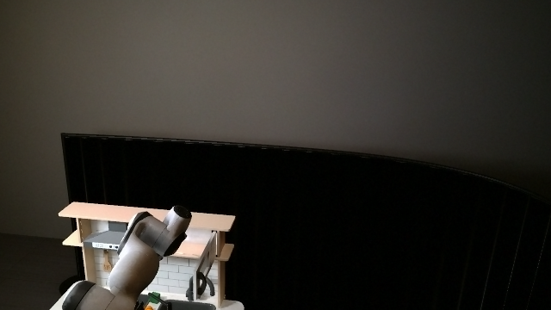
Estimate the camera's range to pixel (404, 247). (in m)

Relative to the camera, pixel (404, 247) sits at a depth of 2.64 m.

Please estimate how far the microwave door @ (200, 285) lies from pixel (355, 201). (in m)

The direct distance between the microwave door @ (200, 285) and pixel (355, 201) works out to 1.19 m.

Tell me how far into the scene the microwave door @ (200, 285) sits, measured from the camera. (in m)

From the lens, the microwave door @ (200, 285) is about 1.69 m away.

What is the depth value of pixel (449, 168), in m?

Pixel (449, 168) sits 2.36 m from the camera.

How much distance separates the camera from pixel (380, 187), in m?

Looking through the camera, pixel (380, 187) is about 2.58 m away.

